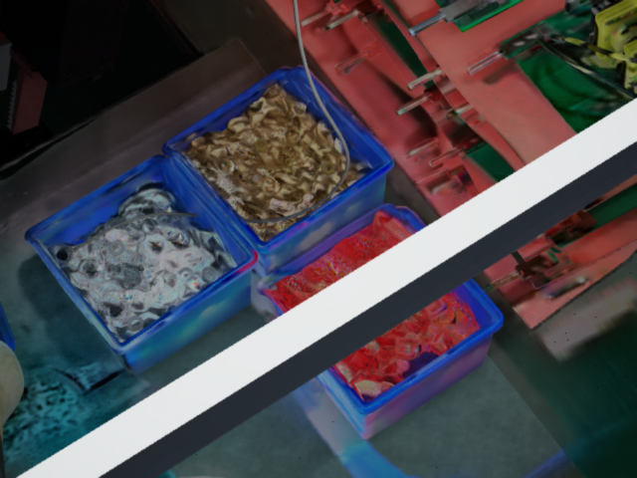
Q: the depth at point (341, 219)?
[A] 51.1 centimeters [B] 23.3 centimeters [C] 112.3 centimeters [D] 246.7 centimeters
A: [C]
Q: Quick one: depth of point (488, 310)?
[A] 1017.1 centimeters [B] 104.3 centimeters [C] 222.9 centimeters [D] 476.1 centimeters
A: [B]
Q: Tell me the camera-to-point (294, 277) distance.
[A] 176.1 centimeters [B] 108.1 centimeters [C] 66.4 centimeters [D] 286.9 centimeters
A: [B]
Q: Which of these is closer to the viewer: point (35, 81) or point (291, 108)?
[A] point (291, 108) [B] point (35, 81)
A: [B]
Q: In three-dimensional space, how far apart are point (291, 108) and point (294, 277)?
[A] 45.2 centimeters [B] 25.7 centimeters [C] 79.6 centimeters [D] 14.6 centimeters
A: [D]
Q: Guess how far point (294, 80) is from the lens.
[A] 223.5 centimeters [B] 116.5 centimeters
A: [B]
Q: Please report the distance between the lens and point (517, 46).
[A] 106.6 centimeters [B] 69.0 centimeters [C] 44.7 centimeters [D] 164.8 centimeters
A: [A]
